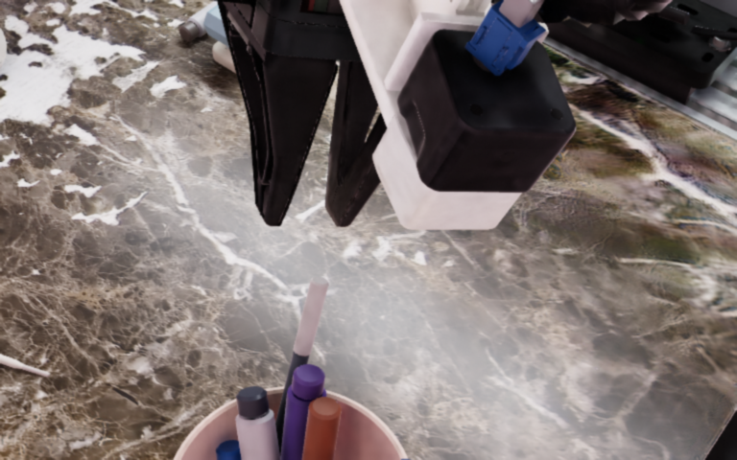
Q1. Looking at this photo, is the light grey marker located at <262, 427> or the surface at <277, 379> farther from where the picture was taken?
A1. The surface at <277, 379>

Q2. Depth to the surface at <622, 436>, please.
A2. 530 millimeters

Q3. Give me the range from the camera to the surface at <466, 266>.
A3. 599 millimeters

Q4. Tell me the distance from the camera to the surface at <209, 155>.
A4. 650 millimeters

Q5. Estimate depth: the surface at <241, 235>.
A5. 608 millimeters

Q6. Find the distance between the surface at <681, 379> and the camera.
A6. 555 millimeters

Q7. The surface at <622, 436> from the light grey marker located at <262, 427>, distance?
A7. 219 millimeters

